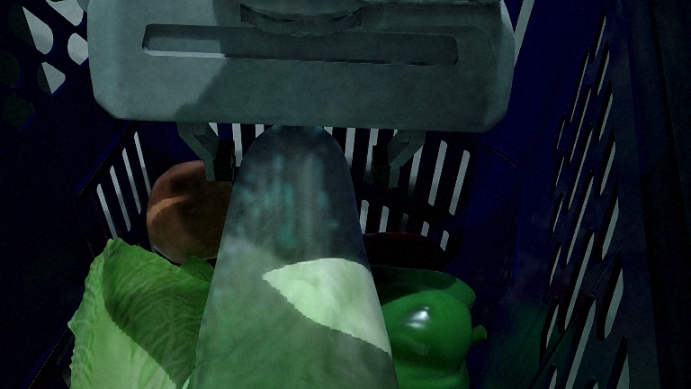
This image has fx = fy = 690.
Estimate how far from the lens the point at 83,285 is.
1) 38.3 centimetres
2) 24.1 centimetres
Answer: 1) 38.3 centimetres
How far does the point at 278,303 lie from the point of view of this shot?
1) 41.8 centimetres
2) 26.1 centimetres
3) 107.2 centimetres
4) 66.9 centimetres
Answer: 2) 26.1 centimetres
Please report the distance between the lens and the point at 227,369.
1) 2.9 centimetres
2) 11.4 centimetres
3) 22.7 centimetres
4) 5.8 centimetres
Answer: 3) 22.7 centimetres
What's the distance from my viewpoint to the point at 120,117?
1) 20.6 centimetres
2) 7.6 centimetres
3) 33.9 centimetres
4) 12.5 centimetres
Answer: 3) 33.9 centimetres
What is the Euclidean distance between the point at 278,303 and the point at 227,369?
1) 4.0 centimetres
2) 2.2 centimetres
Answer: 1) 4.0 centimetres
